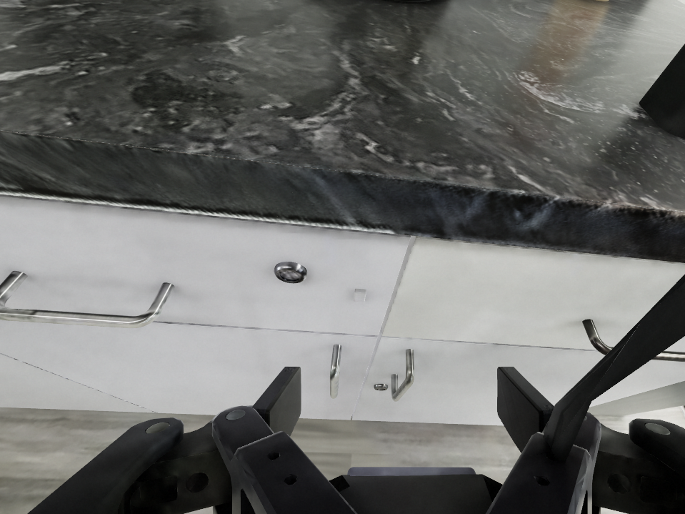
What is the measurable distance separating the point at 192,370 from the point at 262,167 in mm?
409

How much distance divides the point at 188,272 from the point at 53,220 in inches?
2.89

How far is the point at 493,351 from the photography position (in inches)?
12.65

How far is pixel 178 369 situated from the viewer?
0.459m

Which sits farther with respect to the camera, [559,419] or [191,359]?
[191,359]

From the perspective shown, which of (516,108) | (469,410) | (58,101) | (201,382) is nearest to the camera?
(58,101)

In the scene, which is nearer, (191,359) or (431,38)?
(431,38)

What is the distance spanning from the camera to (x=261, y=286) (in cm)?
24.4

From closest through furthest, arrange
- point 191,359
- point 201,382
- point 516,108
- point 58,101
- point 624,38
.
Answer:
point 58,101 → point 516,108 → point 624,38 → point 191,359 → point 201,382

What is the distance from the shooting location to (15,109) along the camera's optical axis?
0.484 feet

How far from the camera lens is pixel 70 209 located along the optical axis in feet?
0.627

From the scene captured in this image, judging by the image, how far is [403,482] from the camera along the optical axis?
0.067m

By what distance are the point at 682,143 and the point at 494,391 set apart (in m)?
0.419

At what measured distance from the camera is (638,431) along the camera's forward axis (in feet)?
0.235

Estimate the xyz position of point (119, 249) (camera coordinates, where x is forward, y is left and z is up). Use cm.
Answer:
(21.9, 13.9, 0.6)

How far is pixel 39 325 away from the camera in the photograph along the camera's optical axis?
34.8 cm

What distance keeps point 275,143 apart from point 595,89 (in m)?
0.238

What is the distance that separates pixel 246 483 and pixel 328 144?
0.126m

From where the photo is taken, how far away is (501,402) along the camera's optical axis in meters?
0.120

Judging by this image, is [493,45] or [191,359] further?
[191,359]

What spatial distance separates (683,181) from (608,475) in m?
0.167

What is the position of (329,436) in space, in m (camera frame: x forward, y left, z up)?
(0.829, 0.021, -0.470)

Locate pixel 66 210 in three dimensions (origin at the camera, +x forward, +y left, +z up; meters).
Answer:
(0.192, 0.148, 0.026)
